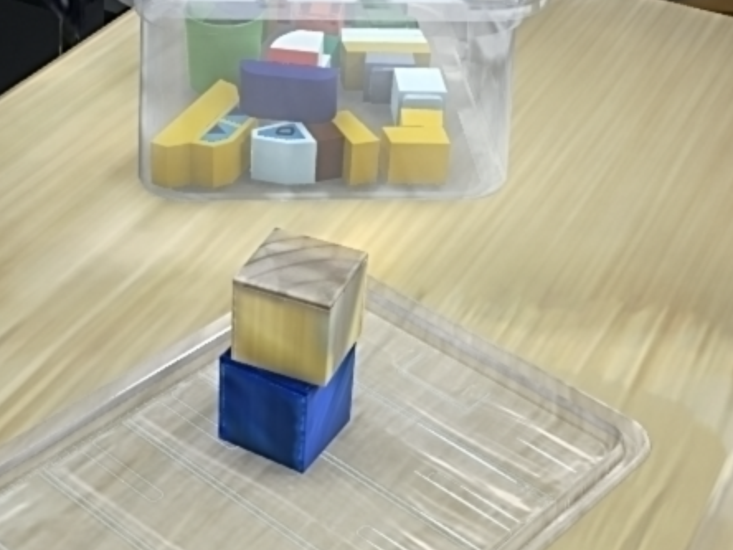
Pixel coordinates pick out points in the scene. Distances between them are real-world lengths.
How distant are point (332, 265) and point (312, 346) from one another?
0.04 m

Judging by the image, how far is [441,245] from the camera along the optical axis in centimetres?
91.6

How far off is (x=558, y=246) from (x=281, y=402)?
0.28m

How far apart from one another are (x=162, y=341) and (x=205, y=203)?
143 millimetres

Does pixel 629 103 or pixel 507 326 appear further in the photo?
pixel 629 103

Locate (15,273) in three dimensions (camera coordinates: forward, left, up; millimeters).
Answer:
(863, 204, 1)

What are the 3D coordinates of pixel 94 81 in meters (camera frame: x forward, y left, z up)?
(1.060, 0.193, 0.137)

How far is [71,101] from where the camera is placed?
3.393ft

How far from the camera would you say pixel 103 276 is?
86.6cm

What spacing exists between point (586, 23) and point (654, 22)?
0.06 metres

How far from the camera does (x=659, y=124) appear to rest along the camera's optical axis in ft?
3.48

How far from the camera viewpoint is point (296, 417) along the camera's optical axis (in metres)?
0.71

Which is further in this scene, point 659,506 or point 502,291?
point 502,291

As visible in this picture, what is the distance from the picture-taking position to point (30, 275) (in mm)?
863

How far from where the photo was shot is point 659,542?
71.6cm

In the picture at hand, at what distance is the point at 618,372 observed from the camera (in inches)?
32.41

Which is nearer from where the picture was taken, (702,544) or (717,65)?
(702,544)
